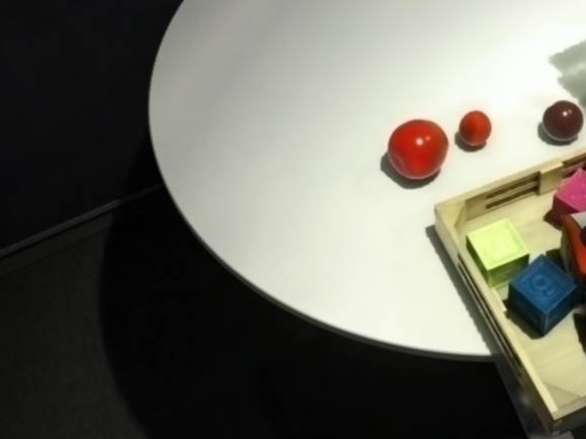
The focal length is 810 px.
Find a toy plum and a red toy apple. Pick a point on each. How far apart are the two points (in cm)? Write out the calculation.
Toy plum: at (561, 122), depth ≈ 104.1 cm
Red toy apple: at (411, 140), depth ≈ 100.4 cm
Difference in the image plane ≈ 19.5 cm
Depth difference = 104.1 − 100.4 = 3.7 cm
Distance = √(difference in the image plane² + depth difference²) = √(19.5² + 3.7²) = 19.8 cm
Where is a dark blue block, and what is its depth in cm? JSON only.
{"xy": [530, 297], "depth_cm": 86.3}
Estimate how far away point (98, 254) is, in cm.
191.6
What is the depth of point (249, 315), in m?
1.77
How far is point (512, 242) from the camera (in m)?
0.91
